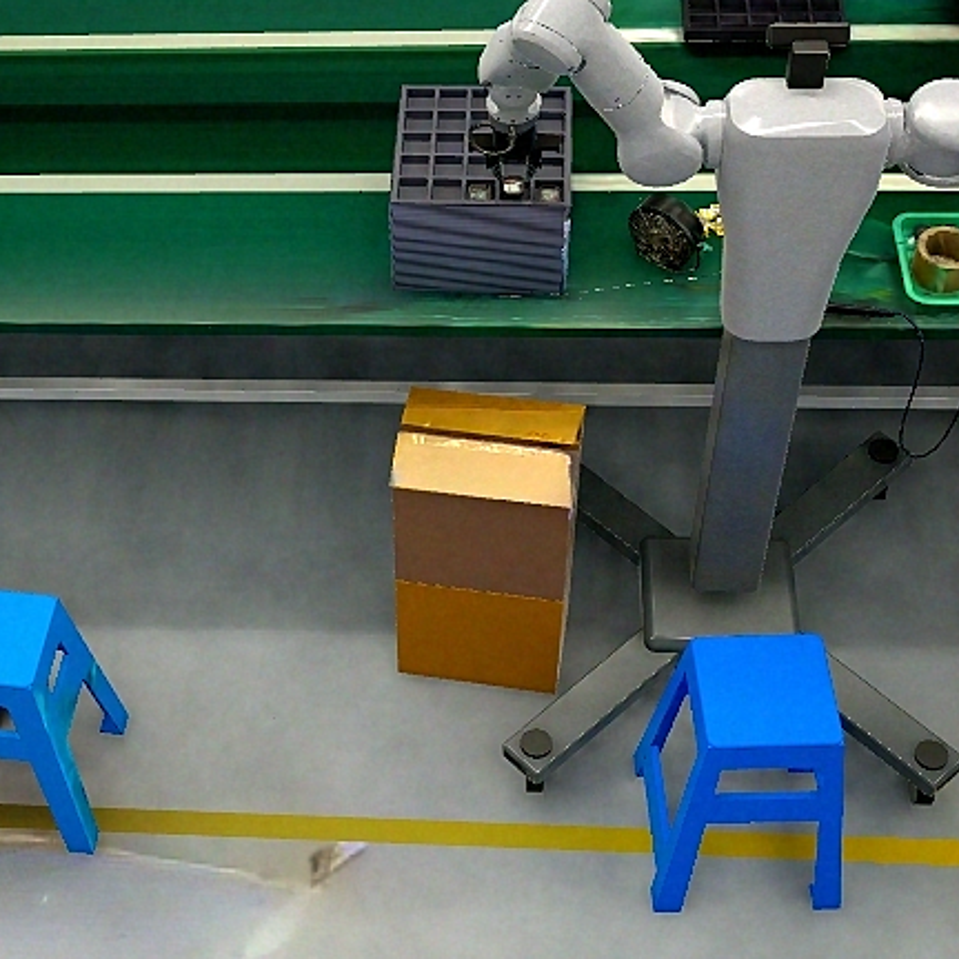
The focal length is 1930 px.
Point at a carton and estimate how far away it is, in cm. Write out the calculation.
Pixel: (522, 649)
Edge pixels: (395, 606), (565, 620)
Apparent size = √((565 − 395)² + (620 − 606)²) = 171 px
Actual size ≈ 30.8 cm
Distance from the camera = focal length × actual size / apparent size = 1930 × 30.8 / 171 = 347.6 cm
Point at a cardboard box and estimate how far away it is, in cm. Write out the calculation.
Pixel: (496, 460)
Edge pixels: (472, 590), (494, 395)
Apparent size = √((494 − 472)² + (590 − 395)²) = 196 px
Actual size ≈ 35.6 cm
Distance from the camera = focal length × actual size / apparent size = 1930 × 35.6 / 196 = 350.6 cm
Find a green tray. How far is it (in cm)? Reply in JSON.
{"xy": [902, 227], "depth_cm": 325.2}
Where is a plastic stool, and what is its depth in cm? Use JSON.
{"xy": [744, 713], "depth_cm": 305.1}
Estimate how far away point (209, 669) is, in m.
3.737
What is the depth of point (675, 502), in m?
3.898
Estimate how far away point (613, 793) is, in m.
3.488
